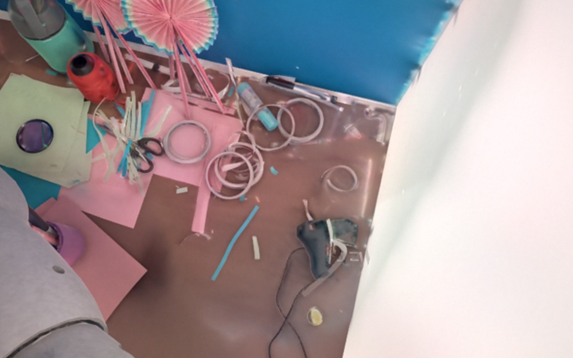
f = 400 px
(1) Say the depth of the paper sheets located at <106, 204>. [inches]
Solution: It's 29.4 inches away.
(2) If I'm looking through this camera, how far away is the teal insulated bottle located at <75, 44> (inches)?
Solution: Roughly 29.9 inches.
(3) Distance of the pink card located at <217, 122> from the lens (inches)?
Solution: Estimated at 31.1 inches.
(4) Work out how far the white tape roll located at <223, 153> is from the camera's viewpoint. [inches]
Solution: I'd say 29.2 inches.
(5) camera to the spot at <336, 262> distance pls
[inches]
Solution: Depth: 27.3 inches.
(6) So how far away from us is the spot at <388, 65> in this picture (inches)?
Solution: The camera is 26.6 inches from the spot at <388, 65>.
(7) How far does the spot at <345, 332> sit from the paper fan located at <197, 17> (inches)?
Solution: Close to 22.3 inches.
(8) Looking at this photo, what's the depth of the paper fan located at <197, 17> (inches)?
Solution: Depth: 24.3 inches.
